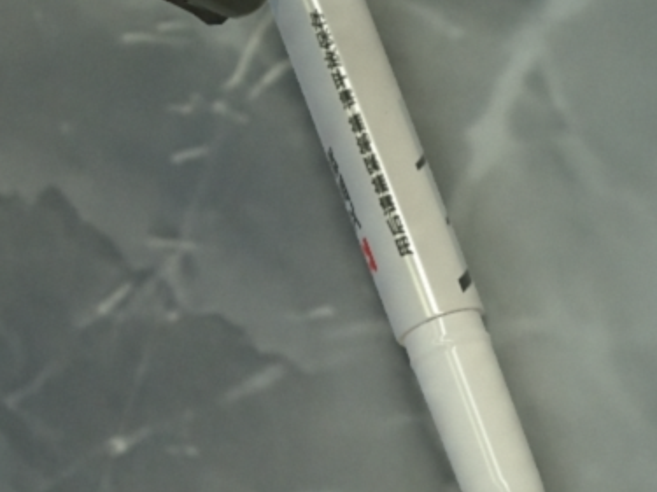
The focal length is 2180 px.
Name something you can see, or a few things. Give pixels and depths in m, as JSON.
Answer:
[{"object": "white pen", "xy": [430, 330], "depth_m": 0.230}]

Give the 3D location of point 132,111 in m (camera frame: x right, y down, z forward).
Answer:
(-0.024, -0.017, 0.268)

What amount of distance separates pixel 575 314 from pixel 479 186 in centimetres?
1.8

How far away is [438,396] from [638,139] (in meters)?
0.034

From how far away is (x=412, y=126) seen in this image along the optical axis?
0.239m

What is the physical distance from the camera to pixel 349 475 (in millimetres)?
245

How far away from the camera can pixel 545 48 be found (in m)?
0.234

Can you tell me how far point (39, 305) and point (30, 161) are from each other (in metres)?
0.019

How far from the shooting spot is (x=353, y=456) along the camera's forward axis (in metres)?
0.244

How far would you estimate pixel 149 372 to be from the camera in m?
0.263

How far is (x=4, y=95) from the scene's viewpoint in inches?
11.07

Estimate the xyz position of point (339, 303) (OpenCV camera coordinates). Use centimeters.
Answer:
(0.1, 0.7, 24.7)

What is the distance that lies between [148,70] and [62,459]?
50 mm

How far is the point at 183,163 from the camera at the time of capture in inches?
10.33

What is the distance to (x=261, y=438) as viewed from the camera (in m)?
0.252
